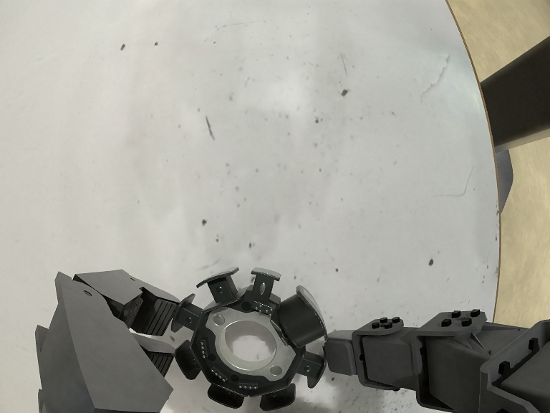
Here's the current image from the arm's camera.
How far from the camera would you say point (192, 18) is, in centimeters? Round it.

~19cm

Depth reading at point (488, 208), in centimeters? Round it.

~19cm

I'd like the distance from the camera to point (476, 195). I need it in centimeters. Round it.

~19cm

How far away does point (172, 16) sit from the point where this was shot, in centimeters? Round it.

~19cm

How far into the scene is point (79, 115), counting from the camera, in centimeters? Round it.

~19cm

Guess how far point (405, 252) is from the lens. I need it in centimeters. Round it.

~18cm

